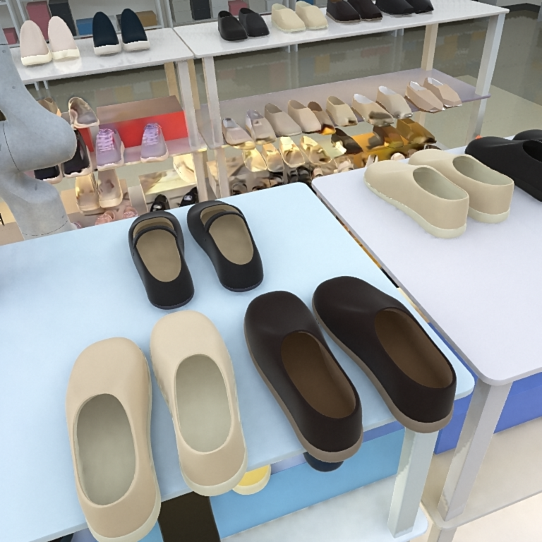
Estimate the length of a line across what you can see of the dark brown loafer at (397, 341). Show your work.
Real size ≈ 7.9 cm
Edges: (362, 371), (420, 324)
Apparent size = sqrt((420 - 362)^2 + (371 - 324)^2) = 75 px
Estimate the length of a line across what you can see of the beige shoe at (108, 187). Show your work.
Real size ≈ 9.0 cm
Edges: (98, 189), (120, 186)
Apparent size = sqrt((120 - 98)^2 + (189 - 186)^2) = 22 px
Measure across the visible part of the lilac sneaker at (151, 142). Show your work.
Real size ≈ 8.1 cm
Edges: (141, 143), (164, 141)
Apparent size = sqrt((164 - 141)^2 + (143 - 141)^2) = 23 px
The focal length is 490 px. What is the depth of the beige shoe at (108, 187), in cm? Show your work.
Distance = focal length * real size / apparent size = 490 * 9.0 / 22 = 200.5 cm
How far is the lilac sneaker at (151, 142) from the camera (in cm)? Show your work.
Distance = focal length * real size / apparent size = 490 * 8.1 / 23 = 172.6 cm
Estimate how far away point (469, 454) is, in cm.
61.7
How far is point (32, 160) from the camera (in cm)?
103.1
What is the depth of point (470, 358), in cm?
54.1
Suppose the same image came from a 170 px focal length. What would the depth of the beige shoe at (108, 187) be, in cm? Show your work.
Distance = focal length * real size / apparent size = 170 * 9.0 / 22 = 69.5 cm
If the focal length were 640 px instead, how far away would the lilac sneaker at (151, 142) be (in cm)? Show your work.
Distance = focal length * real size / apparent size = 640 * 8.1 / 23 = 225.4 cm
